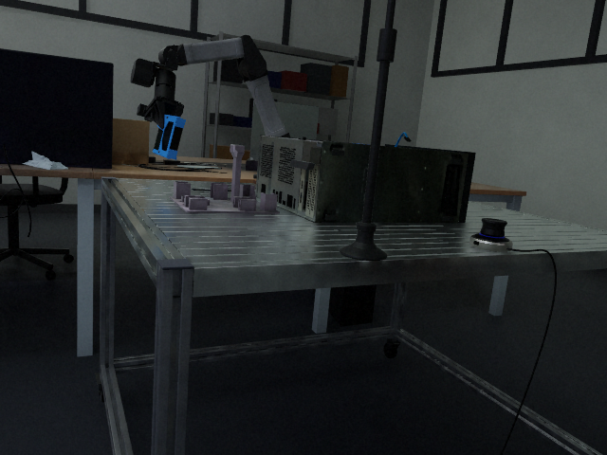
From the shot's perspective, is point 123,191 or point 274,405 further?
point 274,405

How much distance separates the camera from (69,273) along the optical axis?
292.1 cm

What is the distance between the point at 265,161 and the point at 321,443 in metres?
0.886

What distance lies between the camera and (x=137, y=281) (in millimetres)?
2894

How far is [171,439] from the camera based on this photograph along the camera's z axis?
2.251 feet

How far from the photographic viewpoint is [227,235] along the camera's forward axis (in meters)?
0.846

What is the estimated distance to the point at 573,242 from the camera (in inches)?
42.87

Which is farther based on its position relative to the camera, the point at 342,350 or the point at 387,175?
the point at 342,350

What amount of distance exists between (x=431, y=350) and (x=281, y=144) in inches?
45.27

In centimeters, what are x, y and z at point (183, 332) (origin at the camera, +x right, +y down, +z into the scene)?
(-15.9, 13.9, 64.9)

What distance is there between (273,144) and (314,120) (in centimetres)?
135.2

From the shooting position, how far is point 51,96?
178.4 cm

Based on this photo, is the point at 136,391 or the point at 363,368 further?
the point at 363,368

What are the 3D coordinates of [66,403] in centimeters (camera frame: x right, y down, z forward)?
(-77.7, 57.8, 161.0)

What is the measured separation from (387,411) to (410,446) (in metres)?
0.197

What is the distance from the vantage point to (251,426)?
1576 mm

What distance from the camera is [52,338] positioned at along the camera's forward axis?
2059mm
